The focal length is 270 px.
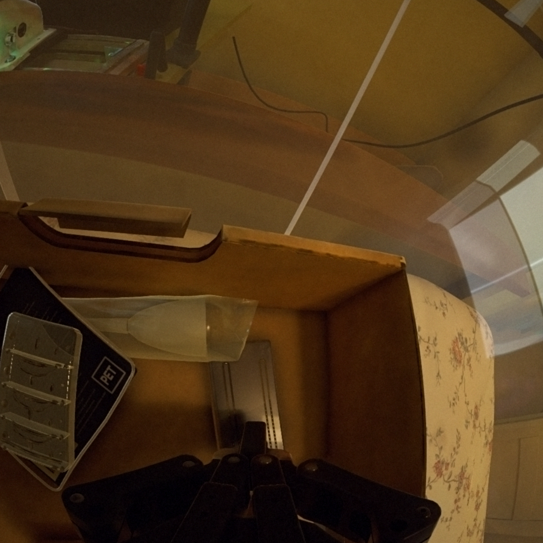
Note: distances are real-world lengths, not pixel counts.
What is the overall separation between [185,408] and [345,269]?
130 millimetres

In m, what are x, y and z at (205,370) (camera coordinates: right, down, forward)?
(-0.044, 0.066, 0.169)

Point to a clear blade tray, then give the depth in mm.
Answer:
[41,347], 101 mm

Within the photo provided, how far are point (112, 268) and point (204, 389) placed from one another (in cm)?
9.6

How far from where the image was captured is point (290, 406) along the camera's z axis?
180 millimetres

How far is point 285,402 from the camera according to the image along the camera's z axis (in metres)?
0.180

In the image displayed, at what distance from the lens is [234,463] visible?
8.9 cm

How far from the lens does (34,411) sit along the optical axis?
88mm

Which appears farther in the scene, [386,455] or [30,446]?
[386,455]

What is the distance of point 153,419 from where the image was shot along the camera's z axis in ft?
0.473

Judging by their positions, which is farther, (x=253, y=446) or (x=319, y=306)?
(x=319, y=306)

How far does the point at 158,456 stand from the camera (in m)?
0.136

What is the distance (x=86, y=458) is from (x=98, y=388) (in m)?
0.061

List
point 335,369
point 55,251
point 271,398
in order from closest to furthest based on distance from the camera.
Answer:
point 55,251
point 271,398
point 335,369

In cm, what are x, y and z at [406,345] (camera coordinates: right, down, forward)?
(7.1, 3.9, 12.8)

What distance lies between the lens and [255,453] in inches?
4.00

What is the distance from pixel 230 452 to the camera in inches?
4.18

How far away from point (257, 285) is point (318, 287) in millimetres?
37
